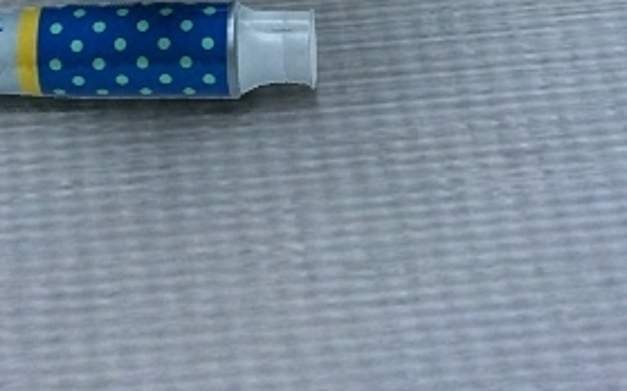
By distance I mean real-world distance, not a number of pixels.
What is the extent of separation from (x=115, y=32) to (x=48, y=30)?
0.085ft

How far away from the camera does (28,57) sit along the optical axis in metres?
1.183

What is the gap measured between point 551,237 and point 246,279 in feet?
0.369

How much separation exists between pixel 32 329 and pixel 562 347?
7.27 inches

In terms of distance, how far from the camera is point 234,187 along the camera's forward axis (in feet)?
3.808

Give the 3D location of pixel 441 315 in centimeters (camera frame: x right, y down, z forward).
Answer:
(4.5, 4.2, 110.1)

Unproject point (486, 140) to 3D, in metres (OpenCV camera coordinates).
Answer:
(0.065, -0.021, 1.182)

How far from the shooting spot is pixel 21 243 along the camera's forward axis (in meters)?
1.136

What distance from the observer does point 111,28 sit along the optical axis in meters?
1.180

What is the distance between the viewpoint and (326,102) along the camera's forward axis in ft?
3.945

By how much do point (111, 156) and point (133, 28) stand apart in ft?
0.160

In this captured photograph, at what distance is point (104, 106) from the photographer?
1.202 m

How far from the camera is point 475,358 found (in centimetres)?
108.2

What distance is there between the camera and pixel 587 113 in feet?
3.920

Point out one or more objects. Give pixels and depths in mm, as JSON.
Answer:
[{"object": "toothpaste tube", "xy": [223, 61], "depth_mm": 1175}]
